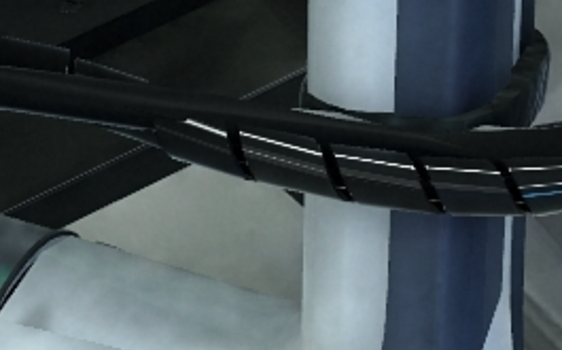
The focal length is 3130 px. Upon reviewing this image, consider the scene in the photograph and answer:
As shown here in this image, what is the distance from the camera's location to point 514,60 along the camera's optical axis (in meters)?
0.616

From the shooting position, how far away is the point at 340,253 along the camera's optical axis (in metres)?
0.601

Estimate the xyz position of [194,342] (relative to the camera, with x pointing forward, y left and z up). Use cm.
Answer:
(63.3, 1.7, -3.4)

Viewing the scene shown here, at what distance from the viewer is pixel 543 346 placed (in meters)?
1.721

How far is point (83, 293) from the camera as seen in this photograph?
643 millimetres

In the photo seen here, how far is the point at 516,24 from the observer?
24.16 inches

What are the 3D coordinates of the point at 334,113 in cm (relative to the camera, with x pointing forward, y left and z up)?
(59.1, -1.0, 1.2)

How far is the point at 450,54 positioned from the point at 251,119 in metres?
0.039

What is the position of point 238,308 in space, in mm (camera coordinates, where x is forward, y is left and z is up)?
(645, 9, -27)

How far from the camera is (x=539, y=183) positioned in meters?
0.579

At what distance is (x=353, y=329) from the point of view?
605mm

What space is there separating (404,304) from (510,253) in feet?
0.148

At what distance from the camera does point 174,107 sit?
58.9cm

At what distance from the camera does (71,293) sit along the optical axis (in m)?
0.643
